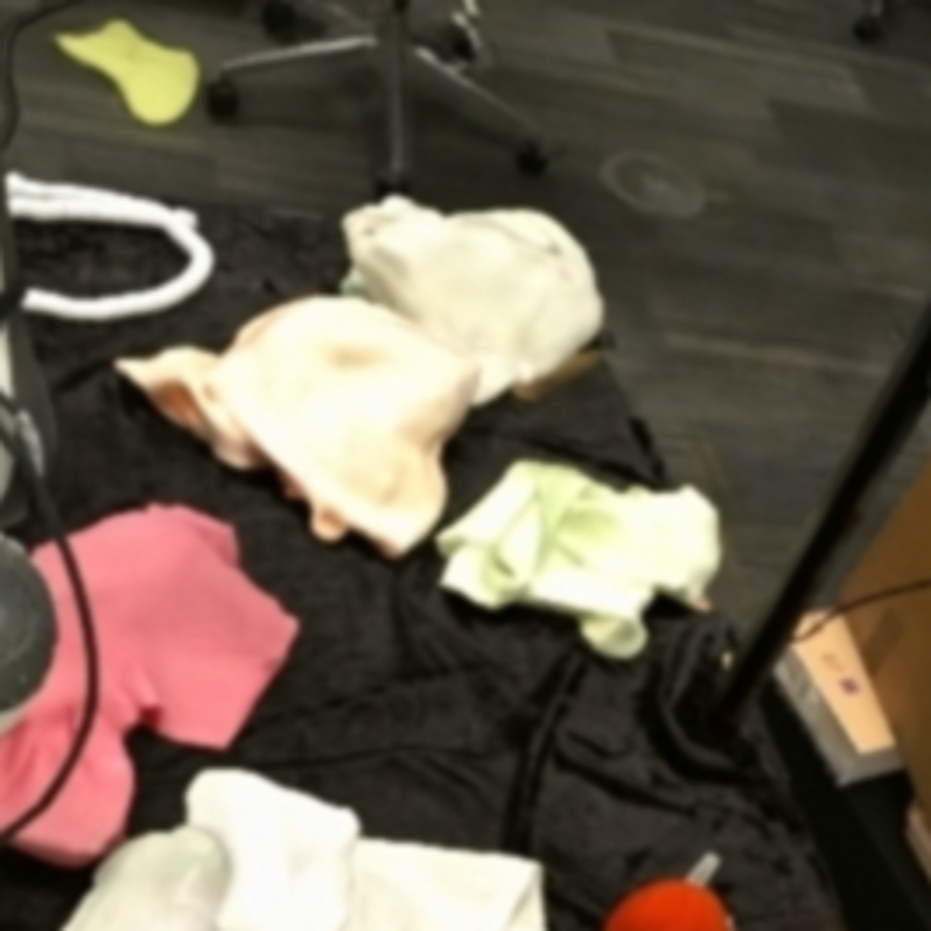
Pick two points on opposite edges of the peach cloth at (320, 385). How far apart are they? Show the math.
True span ~ 15.9 cm
Edges: (255, 468), (382, 308)
Apparent span = sqrt((382 - 255)**2 + (468 - 308)**2) = 204 px
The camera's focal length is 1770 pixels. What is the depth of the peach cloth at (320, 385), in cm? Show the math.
Depth = focal length * true span / apparent span = 1770 * 15.9 / 204 = 138.0 cm
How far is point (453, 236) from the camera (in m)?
1.391
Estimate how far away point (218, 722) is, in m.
1.092
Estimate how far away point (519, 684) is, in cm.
120.6
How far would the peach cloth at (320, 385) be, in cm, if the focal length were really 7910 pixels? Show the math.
Depth = focal length * true span / apparent span = 7910 * 15.9 / 204 = 616.5 cm
